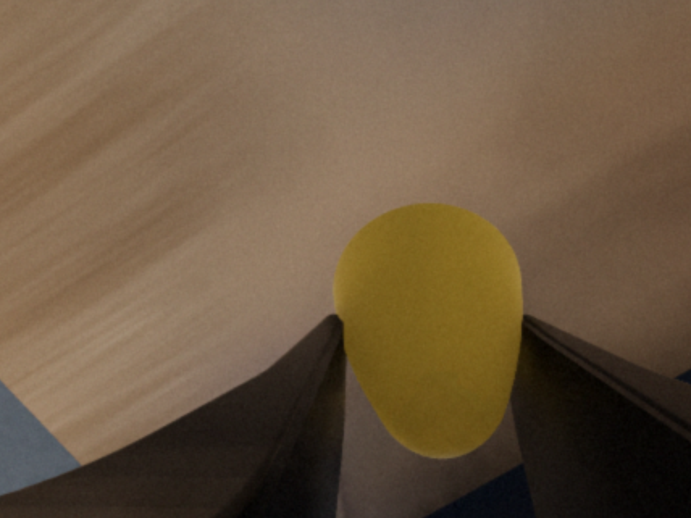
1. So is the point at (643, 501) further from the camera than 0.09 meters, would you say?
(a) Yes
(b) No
(b) No
